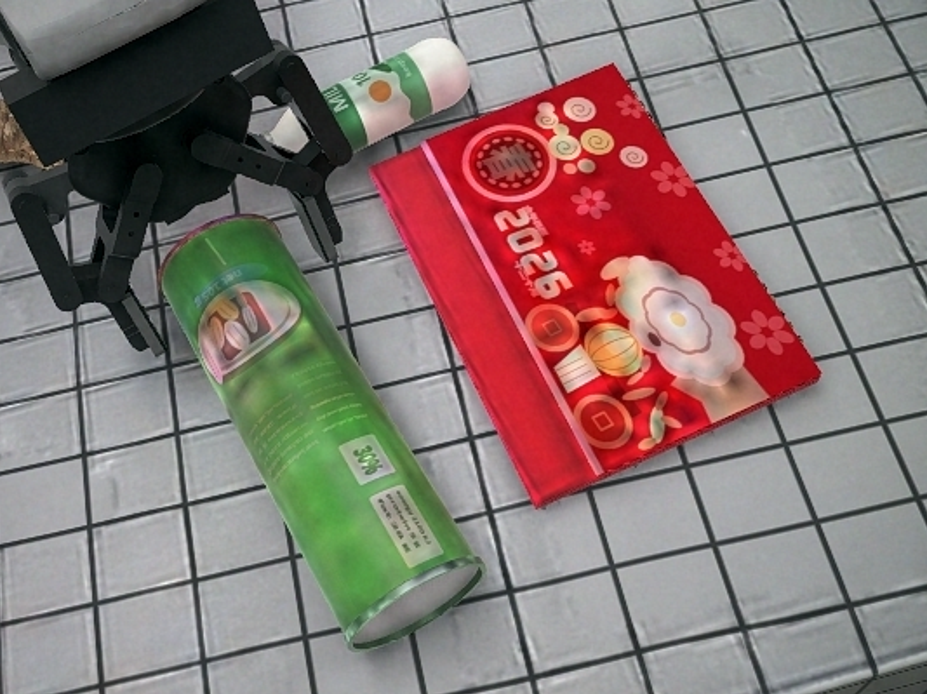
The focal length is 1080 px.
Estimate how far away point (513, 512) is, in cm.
50.0
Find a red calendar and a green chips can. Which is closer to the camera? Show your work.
Red calendar: at (522, 263), depth ~ 54.6 cm
Green chips can: at (317, 399), depth ~ 46.4 cm
Comparison: 46.4 < 54.6
Closer: green chips can
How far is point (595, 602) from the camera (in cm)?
47.7
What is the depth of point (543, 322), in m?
0.53
